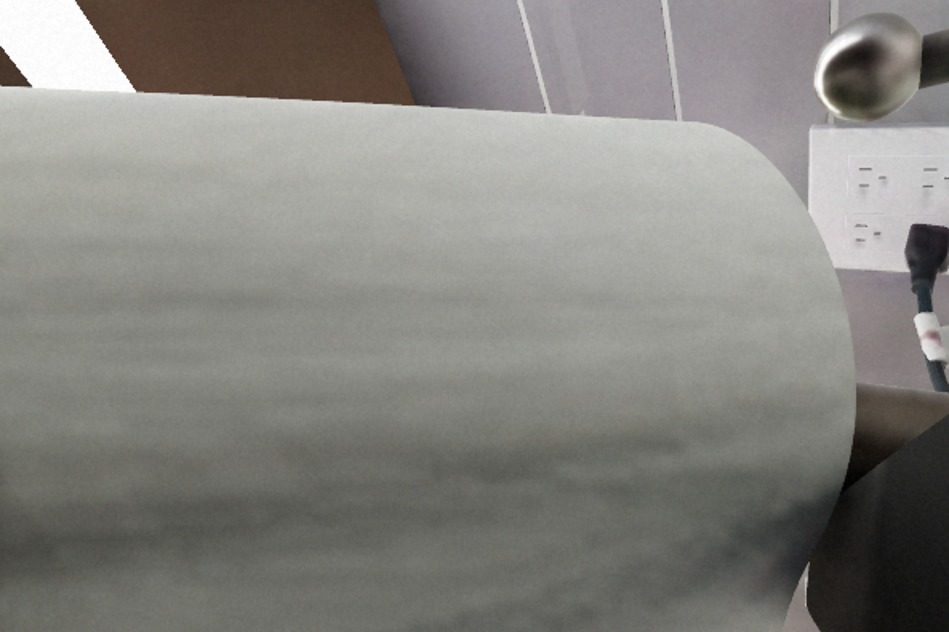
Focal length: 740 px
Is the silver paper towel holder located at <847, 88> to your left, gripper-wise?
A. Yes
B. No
B
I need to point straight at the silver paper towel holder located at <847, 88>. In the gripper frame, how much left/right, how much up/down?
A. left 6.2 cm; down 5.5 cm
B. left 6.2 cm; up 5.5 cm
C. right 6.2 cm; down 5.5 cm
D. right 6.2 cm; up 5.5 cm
D
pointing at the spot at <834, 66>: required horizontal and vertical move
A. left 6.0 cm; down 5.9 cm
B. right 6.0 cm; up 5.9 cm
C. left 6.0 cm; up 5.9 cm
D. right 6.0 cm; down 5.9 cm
B
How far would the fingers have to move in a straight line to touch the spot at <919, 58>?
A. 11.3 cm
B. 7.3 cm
A
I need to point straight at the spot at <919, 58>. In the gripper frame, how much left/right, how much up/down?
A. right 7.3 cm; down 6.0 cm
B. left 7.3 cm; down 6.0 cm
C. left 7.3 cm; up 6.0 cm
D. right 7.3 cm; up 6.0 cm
D
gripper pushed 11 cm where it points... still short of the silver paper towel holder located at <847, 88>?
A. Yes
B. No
B
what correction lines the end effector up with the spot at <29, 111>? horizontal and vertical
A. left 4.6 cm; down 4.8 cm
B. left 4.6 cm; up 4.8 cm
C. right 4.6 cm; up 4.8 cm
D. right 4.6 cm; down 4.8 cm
B
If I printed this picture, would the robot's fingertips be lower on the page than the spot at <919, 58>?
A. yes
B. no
A
